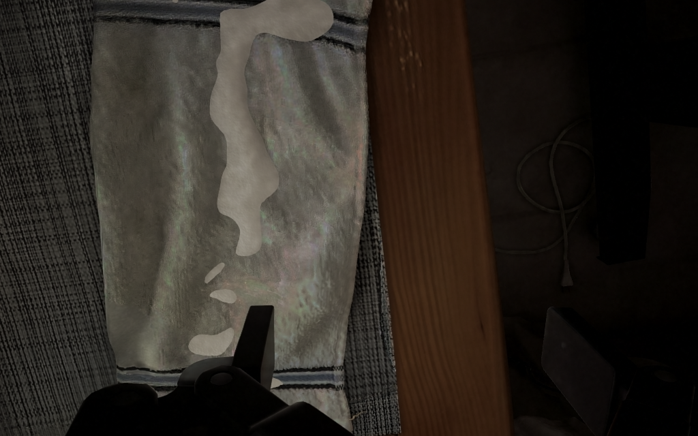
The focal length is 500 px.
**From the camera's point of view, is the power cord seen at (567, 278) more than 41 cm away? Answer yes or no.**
yes

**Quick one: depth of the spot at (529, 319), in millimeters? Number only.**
1025

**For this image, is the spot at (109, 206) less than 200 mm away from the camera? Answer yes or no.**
no

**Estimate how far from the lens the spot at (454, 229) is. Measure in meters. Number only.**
0.318

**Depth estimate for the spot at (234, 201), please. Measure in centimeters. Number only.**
30.4

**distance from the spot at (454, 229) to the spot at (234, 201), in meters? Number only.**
0.138

